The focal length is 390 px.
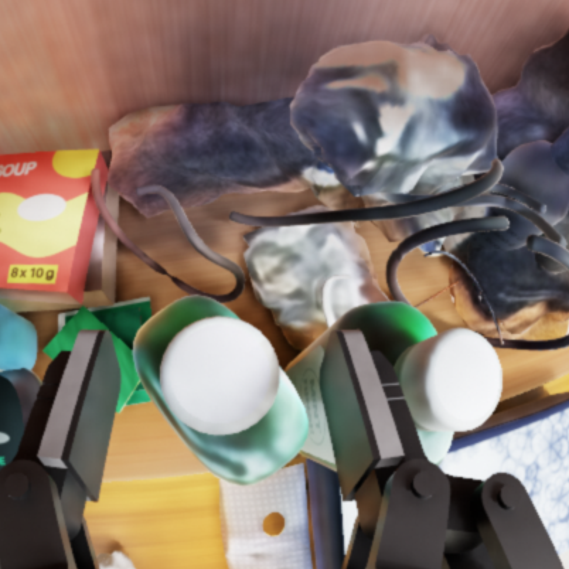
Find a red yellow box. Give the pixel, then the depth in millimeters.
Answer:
[14, 258], 217 millimeters

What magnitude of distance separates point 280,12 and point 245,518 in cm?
35.8

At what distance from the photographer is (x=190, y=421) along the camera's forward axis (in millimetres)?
89

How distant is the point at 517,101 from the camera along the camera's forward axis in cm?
28.0

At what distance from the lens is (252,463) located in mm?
123

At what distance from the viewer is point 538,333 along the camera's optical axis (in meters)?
0.336

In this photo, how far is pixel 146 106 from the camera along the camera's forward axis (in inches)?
11.00

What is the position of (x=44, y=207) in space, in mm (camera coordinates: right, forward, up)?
(-166, 232, 57)

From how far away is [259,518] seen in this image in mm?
242

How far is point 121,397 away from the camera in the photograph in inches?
9.97

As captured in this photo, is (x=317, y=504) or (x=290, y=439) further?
(x=317, y=504)

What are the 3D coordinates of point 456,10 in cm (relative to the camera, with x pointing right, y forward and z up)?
(14.5, 23.5, 21.3)

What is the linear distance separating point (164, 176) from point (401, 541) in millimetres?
293

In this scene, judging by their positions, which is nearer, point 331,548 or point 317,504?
point 331,548

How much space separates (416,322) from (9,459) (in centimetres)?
26.7

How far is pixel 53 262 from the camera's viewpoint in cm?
22.1

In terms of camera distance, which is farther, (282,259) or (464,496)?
(282,259)

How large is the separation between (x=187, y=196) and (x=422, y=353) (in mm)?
253
